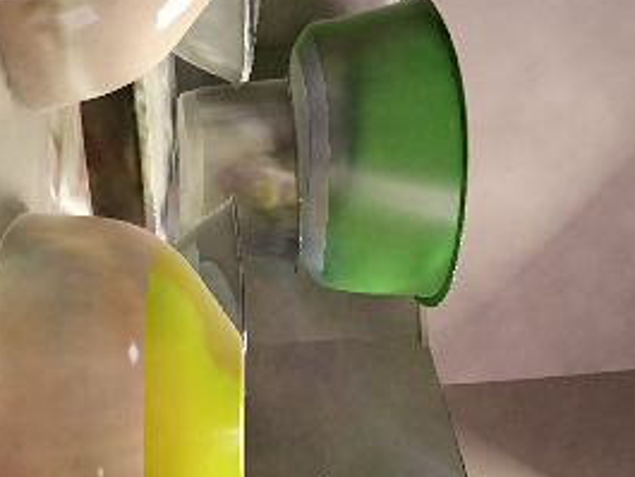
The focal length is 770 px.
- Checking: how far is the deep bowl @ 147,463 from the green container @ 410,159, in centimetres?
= 55.3
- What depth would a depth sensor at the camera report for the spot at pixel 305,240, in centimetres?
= 79.0
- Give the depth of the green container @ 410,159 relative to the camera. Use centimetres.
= 70.9
